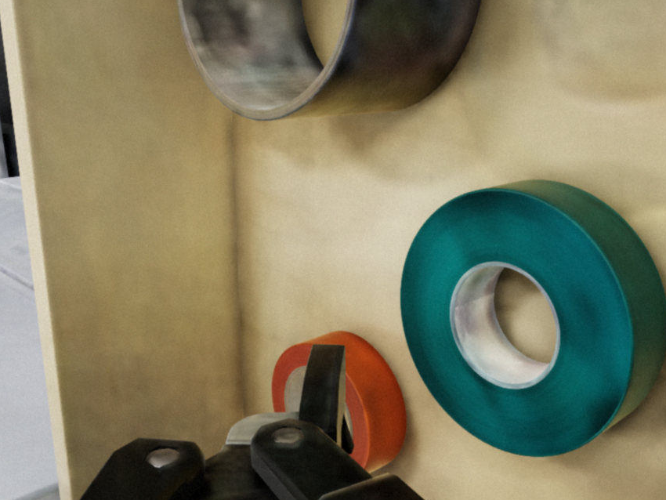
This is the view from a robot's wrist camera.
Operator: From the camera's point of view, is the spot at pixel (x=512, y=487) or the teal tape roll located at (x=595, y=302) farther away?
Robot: I'd go with the spot at pixel (x=512, y=487).
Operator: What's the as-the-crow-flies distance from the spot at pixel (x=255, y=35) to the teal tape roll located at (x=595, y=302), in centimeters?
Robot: That's roughly 13.9 centimeters.
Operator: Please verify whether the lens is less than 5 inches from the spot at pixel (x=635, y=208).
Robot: No
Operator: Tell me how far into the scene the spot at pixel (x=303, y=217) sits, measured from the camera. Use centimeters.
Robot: Depth: 28.2 centimeters.
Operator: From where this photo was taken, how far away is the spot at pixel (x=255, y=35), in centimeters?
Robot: The camera is 24.7 centimeters from the spot at pixel (x=255, y=35).
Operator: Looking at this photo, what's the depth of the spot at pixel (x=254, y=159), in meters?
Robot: 0.298 meters, roughly.
